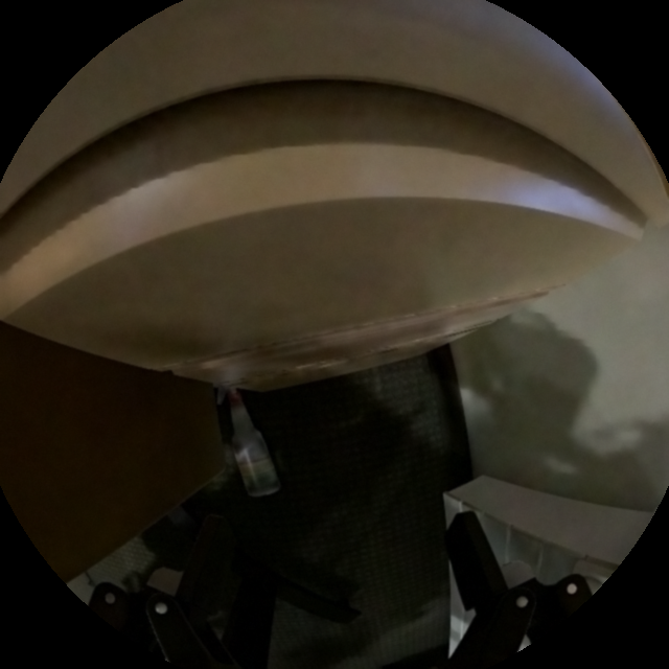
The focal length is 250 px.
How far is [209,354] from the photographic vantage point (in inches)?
5.14

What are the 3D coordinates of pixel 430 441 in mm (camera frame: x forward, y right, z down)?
(639, 271, 304)

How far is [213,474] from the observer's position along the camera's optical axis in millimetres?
381

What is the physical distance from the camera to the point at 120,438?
0.18 meters

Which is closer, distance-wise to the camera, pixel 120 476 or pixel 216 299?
pixel 216 299

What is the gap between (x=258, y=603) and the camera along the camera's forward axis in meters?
0.30

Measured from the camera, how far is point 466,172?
0.146ft

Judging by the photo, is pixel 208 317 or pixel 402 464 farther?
pixel 402 464

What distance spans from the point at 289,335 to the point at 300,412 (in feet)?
1.76

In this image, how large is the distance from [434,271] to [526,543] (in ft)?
1.34

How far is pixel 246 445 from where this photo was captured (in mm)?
537

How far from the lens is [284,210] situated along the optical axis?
4.4 cm

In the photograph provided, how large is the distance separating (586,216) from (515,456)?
0.49 metres

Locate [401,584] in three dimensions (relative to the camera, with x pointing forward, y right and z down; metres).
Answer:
(0.505, 0.216, 0.802)

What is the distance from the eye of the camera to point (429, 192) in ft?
0.15

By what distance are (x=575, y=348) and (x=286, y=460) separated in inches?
25.84

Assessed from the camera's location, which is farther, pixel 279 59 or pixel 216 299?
pixel 216 299
